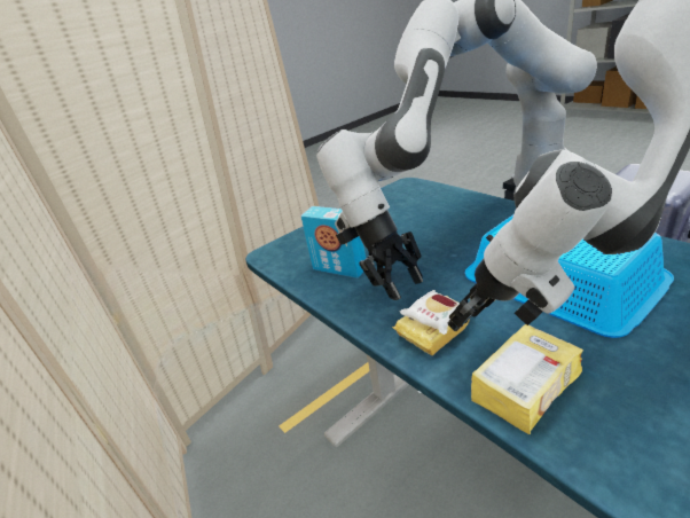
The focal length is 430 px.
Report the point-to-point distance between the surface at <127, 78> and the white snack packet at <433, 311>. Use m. about 1.095 meters
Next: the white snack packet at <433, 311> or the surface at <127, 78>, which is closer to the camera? the white snack packet at <433, 311>
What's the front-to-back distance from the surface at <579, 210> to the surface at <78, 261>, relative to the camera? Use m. about 0.680 meters
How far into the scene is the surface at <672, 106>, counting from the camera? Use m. about 0.569 meters
